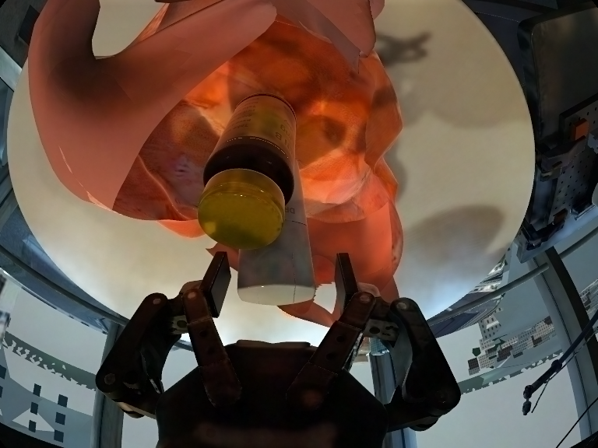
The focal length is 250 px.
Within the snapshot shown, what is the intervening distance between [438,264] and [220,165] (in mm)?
369

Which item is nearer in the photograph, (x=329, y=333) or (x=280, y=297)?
(x=329, y=333)

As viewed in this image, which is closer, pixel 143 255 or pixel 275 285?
pixel 275 285

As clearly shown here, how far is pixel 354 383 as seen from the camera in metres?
0.077

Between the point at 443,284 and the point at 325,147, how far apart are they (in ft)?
1.222

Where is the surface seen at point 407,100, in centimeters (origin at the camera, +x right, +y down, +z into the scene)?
(8.7, -9.9, 17.4)

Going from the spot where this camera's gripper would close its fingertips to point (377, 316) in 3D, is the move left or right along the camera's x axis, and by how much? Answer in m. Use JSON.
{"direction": "right", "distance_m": 0.047}

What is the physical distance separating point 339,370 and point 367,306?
39 mm

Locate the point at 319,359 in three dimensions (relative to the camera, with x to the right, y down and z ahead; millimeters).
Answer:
(7, 48, 81)

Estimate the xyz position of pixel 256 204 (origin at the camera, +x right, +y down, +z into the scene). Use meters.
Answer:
(-0.017, -0.008, 0.102)

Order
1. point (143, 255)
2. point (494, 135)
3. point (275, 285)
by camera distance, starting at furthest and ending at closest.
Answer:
1. point (143, 255)
2. point (494, 135)
3. point (275, 285)

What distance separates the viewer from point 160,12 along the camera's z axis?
63mm

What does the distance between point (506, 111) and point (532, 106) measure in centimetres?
12.7

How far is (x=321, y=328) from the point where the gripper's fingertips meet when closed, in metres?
0.452

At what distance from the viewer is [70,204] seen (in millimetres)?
242

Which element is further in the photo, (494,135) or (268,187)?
(494,135)

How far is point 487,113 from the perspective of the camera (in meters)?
0.173

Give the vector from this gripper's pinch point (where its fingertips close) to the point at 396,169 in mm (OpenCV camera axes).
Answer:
(104, -75, 61)

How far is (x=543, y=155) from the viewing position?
21.6 cm

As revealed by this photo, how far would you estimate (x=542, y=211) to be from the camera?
33.7 cm

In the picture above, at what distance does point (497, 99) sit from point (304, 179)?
0.201 m

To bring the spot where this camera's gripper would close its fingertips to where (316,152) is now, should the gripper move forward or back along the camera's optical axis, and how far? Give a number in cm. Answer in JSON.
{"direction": "forward", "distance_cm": 4.6}

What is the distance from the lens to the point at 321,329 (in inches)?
22.00

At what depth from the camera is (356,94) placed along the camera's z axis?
0.544 feet

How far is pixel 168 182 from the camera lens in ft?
0.742

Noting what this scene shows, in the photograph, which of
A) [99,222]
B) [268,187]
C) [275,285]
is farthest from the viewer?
[99,222]

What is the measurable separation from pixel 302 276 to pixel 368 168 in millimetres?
130
